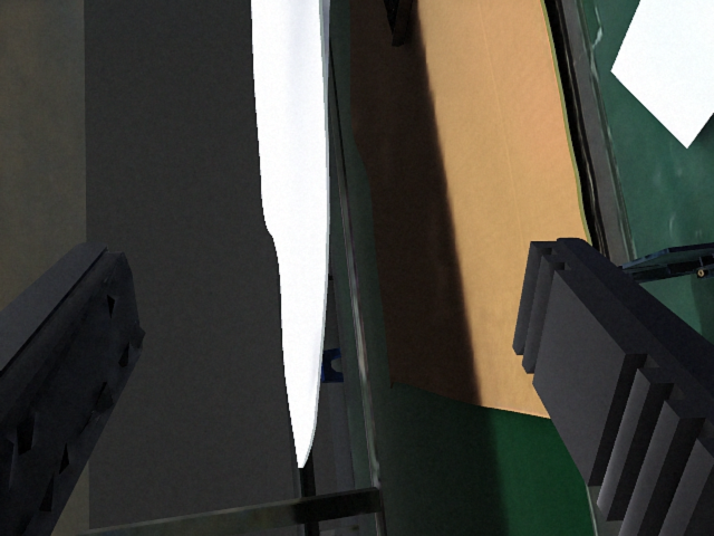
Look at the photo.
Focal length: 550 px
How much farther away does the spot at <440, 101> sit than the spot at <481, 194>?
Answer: 3.0 in.
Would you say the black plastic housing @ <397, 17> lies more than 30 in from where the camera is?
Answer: No.
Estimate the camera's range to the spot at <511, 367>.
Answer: 15.7 in.
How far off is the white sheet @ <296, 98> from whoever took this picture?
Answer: 4.6 in.
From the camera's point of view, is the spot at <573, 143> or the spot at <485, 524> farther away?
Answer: The spot at <485, 524>.
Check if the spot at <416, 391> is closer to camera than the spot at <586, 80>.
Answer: No.
